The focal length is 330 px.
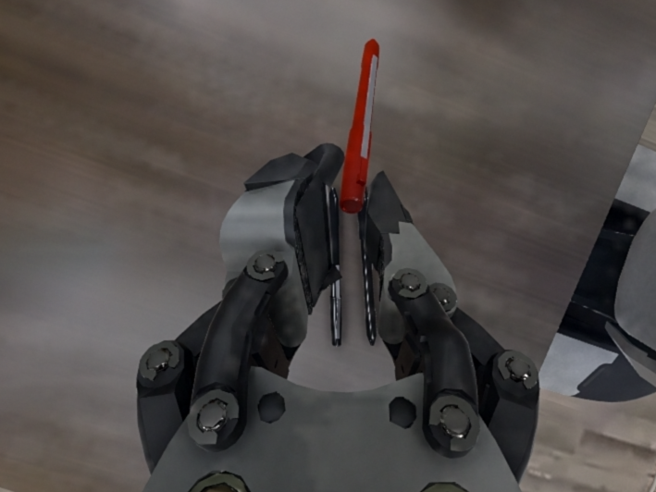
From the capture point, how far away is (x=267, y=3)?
0.283m

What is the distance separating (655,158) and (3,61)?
3.514ft

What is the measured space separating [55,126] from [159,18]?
0.422 ft

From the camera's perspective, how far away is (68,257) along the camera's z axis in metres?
0.314

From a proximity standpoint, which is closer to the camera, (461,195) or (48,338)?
(461,195)

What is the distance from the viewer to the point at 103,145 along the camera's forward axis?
301 millimetres

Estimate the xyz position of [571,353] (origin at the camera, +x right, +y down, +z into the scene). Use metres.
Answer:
(0.549, 0.240, 0.717)

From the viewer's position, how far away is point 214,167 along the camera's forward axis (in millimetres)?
301

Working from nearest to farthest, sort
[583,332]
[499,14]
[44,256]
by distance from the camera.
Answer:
[499,14] < [44,256] < [583,332]

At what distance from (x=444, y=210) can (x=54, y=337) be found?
37.5cm

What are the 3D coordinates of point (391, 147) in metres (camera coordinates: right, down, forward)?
(0.060, -0.089, 0.295)

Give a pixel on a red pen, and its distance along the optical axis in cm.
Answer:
(370,63), 18.6 cm

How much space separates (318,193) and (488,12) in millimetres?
298

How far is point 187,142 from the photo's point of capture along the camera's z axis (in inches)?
11.78

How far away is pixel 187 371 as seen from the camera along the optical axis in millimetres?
82

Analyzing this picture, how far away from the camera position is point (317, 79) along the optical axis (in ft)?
0.950

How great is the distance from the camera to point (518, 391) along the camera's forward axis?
0.244 feet

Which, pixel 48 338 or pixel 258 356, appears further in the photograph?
pixel 48 338
